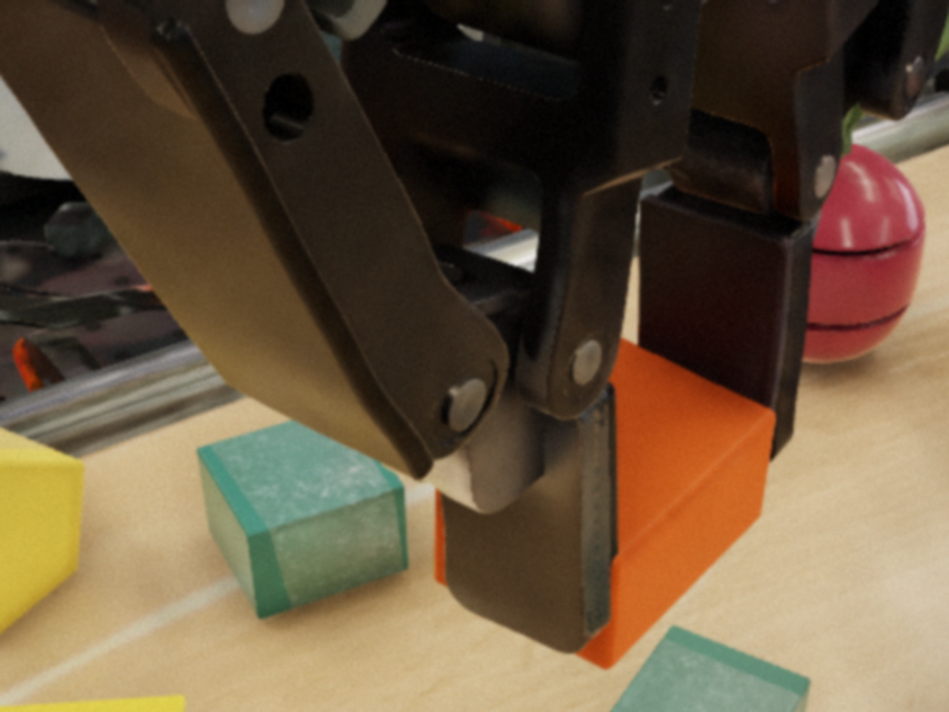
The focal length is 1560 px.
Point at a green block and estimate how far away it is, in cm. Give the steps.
Location: (349, 514)
Edge pixels: (280, 424), (333, 594)
Span in the image = sqrt((333 - 280)^2 + (594 - 424)^2) = 178 px
Actual span ≈ 3.9 cm
Depth = focal length * actual span / span in the image = 1560 * 3.9 / 178 = 34.2 cm
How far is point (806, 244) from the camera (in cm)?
19.4
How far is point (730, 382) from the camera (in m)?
0.205
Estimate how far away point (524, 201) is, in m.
0.153
